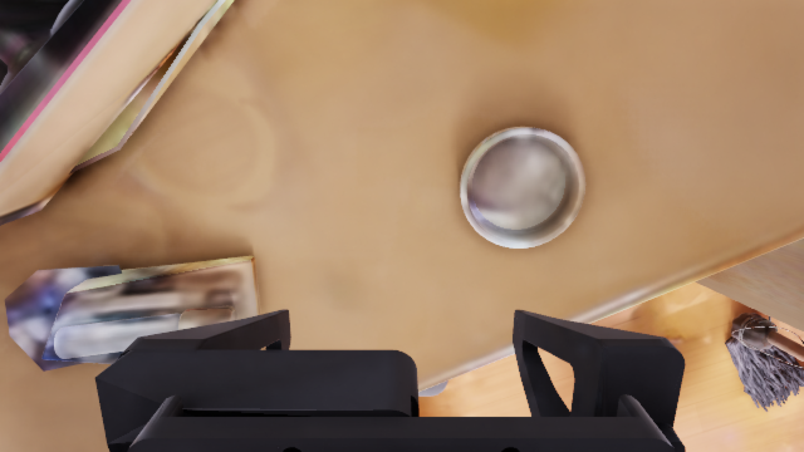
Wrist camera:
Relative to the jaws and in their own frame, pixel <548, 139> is 0.097 m to the right, 0.055 m up and 0.150 m forward.
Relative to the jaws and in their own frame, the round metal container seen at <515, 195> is 0.079 m to the right, 0.017 m up and 0.153 m forward.
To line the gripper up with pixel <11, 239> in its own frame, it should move 0.289 m to the left and 0.020 m down.
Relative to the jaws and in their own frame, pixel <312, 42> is 0.058 m to the left, 0.116 m up and 0.159 m forward.
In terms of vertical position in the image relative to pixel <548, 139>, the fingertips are further down.
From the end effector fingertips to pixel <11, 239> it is 0.335 m.
